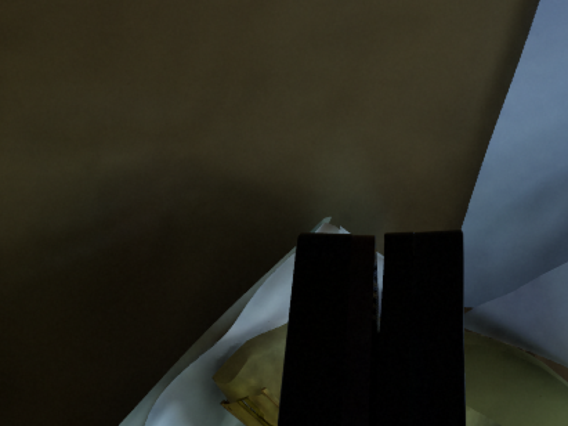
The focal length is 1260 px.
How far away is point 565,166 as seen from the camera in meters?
0.296

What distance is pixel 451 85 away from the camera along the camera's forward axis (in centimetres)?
28.2

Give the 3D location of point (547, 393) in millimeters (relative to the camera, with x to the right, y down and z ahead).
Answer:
(66, 45, 310)

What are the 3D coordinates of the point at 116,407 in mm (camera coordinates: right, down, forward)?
(-48, 56, 369)

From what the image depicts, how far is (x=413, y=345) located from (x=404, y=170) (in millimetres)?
200

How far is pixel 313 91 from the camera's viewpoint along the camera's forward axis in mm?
284

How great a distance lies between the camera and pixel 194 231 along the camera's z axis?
317mm

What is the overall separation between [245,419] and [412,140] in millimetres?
78

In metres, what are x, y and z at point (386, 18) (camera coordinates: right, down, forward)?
(0.022, -0.041, 0.270)

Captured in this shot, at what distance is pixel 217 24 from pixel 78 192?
6.1 cm

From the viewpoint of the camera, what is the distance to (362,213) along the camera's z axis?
0.312 m

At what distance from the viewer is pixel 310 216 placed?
313 millimetres

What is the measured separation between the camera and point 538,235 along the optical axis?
31.3 centimetres

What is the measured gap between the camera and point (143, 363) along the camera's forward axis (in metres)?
0.354

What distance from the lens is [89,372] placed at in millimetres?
358

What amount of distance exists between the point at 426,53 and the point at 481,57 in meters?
0.012

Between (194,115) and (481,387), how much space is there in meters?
0.095

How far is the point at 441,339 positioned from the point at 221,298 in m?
0.233
